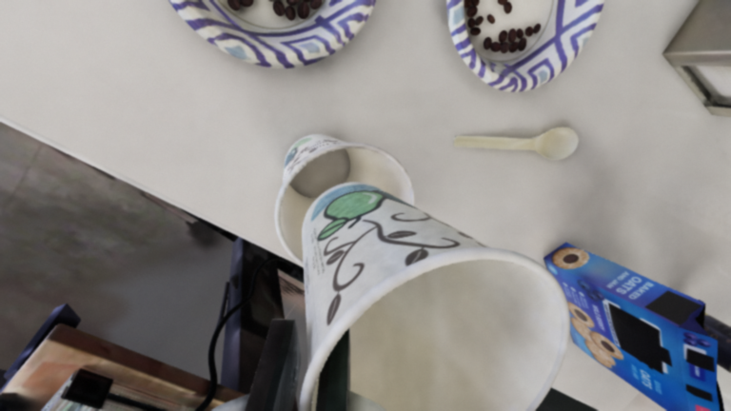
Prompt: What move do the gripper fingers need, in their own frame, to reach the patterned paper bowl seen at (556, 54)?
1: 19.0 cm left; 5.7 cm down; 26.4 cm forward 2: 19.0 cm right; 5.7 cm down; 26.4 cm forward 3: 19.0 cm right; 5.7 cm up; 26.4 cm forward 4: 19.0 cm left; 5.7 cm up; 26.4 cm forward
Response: 3

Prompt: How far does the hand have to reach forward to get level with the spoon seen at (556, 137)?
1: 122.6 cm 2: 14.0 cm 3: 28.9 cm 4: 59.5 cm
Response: 3

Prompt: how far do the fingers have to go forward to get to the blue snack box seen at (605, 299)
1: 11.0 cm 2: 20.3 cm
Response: 2

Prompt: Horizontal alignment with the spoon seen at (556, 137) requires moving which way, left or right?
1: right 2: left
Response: 1

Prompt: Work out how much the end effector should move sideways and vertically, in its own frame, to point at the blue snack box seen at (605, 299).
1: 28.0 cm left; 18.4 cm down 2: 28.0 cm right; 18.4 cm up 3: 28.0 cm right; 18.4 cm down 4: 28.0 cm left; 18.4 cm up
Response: 3

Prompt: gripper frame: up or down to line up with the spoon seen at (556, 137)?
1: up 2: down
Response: 2

